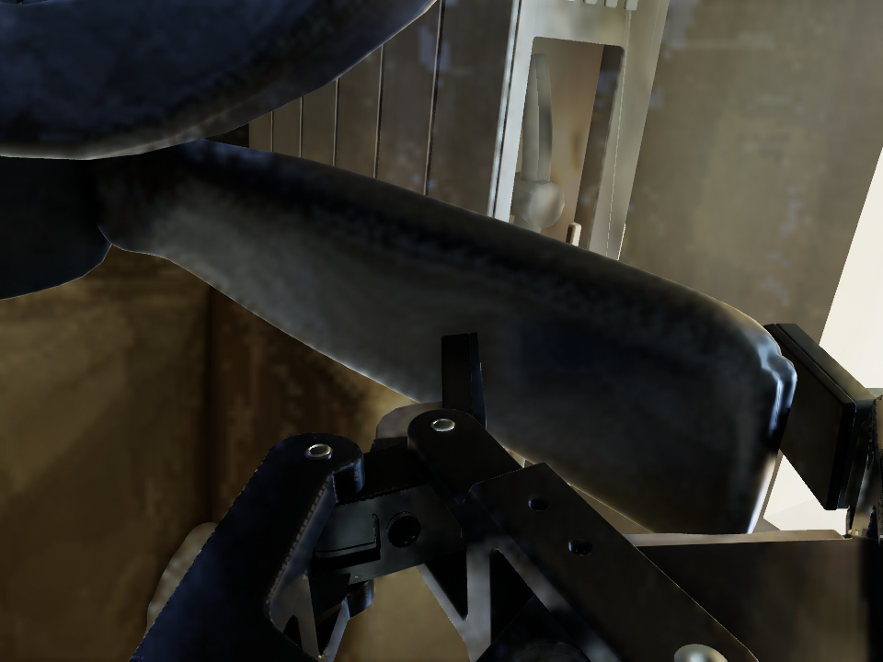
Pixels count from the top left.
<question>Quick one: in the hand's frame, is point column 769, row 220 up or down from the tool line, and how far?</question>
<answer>Down: 1.8 in</answer>
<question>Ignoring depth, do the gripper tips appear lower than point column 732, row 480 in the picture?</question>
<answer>No</answer>
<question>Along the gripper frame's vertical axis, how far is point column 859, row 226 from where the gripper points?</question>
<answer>Down: 1.4 in</answer>
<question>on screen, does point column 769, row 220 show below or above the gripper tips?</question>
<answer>Above</answer>
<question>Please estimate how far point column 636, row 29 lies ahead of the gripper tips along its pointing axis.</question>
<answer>Approximately 12.8 in</answer>
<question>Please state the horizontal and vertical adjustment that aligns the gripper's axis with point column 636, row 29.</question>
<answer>Right: 2.9 in, then up: 2.5 in</answer>
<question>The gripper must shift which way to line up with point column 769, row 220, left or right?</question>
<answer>Right</answer>
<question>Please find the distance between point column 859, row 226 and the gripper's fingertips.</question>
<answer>Approximately 12.4 in</answer>
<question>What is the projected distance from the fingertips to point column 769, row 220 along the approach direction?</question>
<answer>Approximately 11.6 in</answer>
